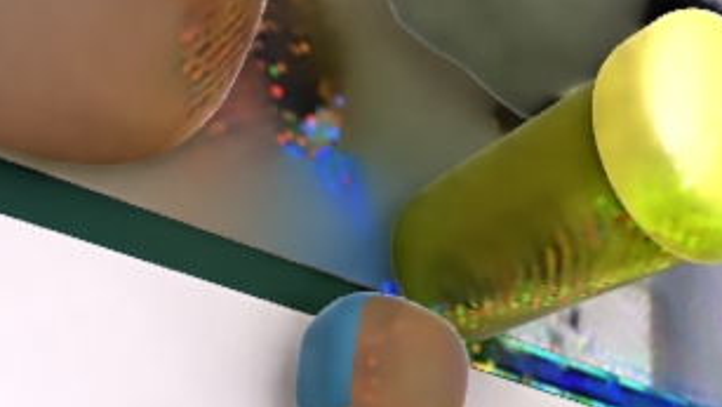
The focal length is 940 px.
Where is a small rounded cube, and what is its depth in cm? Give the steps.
Position in the image: (393, 372)
Edges: (296, 358), (467, 392)
Apparent size = √((467 − 296)² + (392 − 358)²) = 174 px
Real size ≈ 5.8 cm
Depth = focal length × real size / apparent size = 940 × 5.8 / 174 = 31.3 cm
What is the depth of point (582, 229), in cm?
29.2
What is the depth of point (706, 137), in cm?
26.7
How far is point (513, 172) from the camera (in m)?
0.31
